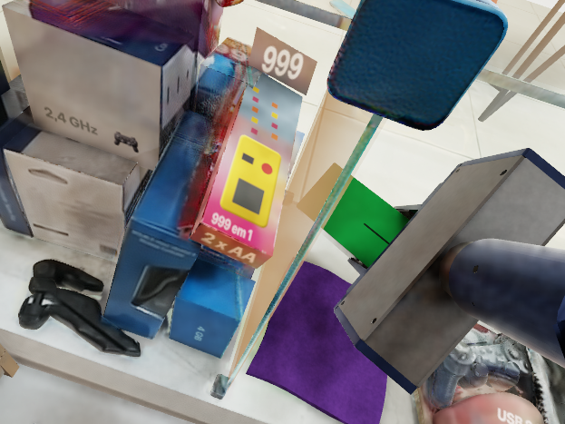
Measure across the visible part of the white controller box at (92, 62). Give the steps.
Actual span: about 13.8 cm
Edges: (64, 136), (115, 4)
Span in the image = sqrt((115 - 64)^2 + (136 - 4)^2) = 142 px
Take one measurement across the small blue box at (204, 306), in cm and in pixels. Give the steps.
Actual span: about 6.6 cm
Edges: (175, 294), (241, 321)
Span in the image = sqrt((241 - 175)^2 + (321 - 294)^2) = 71 px
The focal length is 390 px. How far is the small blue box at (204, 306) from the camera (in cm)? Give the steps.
Depth = focal length * actual span / span in the image = 390 * 6.6 / 71 = 36.3 cm
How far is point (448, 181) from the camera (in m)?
0.30
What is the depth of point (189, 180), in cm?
35.6
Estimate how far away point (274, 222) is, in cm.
31.2
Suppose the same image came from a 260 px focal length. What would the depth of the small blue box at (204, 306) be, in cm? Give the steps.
Depth = focal length * actual span / span in the image = 260 * 6.6 / 71 = 24.2 cm
